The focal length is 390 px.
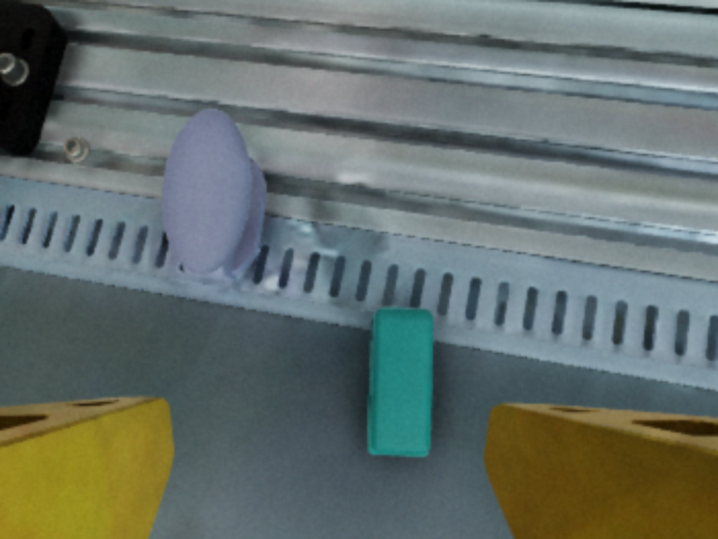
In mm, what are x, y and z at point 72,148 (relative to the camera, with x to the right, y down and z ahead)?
(-130, -52, 162)

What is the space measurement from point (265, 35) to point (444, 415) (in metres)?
0.183

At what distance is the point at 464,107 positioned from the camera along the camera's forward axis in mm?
185

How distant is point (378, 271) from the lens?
0.165m

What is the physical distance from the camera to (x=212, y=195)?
0.134m

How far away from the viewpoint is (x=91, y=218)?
6.38 inches

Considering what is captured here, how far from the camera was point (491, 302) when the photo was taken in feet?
0.540

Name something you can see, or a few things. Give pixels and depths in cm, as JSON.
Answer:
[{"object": "green stapler", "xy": [386, 435], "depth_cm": 12.9}, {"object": "purple stapler", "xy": [228, 216], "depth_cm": 13.5}]

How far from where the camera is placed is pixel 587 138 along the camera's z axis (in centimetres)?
18.4

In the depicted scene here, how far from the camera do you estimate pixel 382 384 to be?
13.1 centimetres

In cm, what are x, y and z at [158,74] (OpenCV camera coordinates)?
(-9.8, -8.8, 18.1)

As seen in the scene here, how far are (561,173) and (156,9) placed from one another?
217mm

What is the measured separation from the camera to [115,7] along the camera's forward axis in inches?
8.49

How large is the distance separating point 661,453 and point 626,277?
0.149 meters
